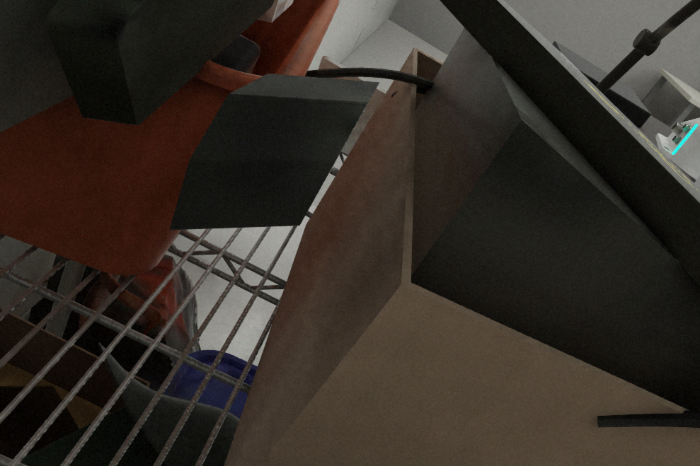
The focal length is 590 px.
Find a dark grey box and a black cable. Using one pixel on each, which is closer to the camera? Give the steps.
Dark grey box: pixel (248, 160), depth ≈ 16.0 cm
Black cable: pixel (422, 80), depth ≈ 38.3 cm
Compare the depths: 16.0 < 38.3
Closer: dark grey box
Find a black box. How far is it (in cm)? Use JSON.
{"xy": [654, 178], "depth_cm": 23.1}
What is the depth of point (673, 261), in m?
0.223
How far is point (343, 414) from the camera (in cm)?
23.5
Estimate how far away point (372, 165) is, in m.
0.368
